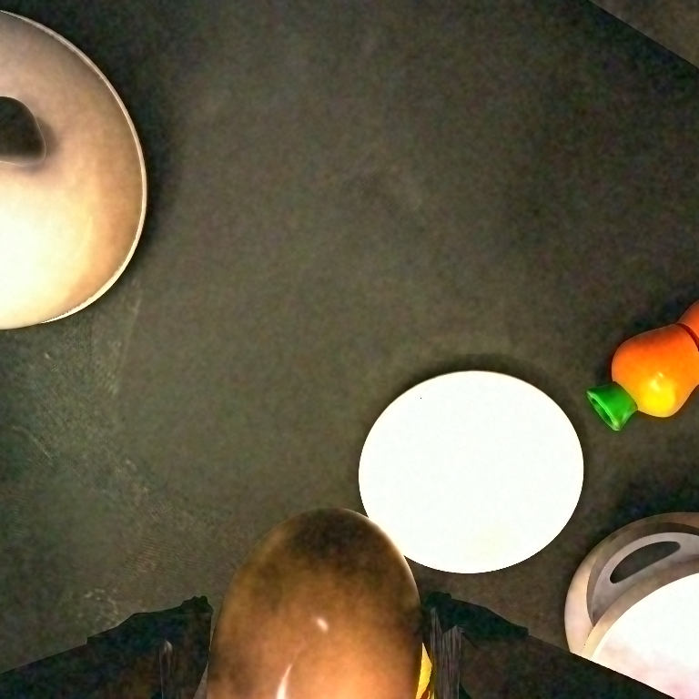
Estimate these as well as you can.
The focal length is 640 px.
the orange toy vegetable at (650, 365) target offset from the jaw tips (metres; use signs: + is left and down and forward): (-0.126, -0.025, 0.122)
forward gap from the jaw tips along the gripper's axis to the white saucer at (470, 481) (metres): 0.156
the white saucer side relative to gripper (left/right): right
